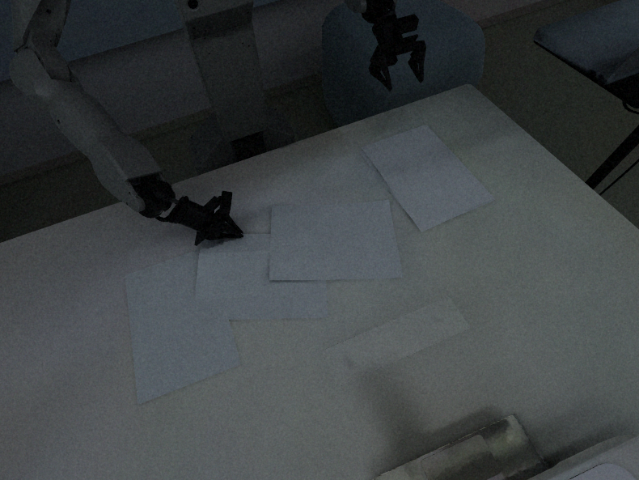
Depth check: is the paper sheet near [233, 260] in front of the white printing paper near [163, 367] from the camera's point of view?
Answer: no
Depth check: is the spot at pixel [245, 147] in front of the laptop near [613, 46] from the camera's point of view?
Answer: no
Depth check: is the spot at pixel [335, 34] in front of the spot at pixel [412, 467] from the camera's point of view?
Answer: no
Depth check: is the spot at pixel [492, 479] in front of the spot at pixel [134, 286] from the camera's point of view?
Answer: yes
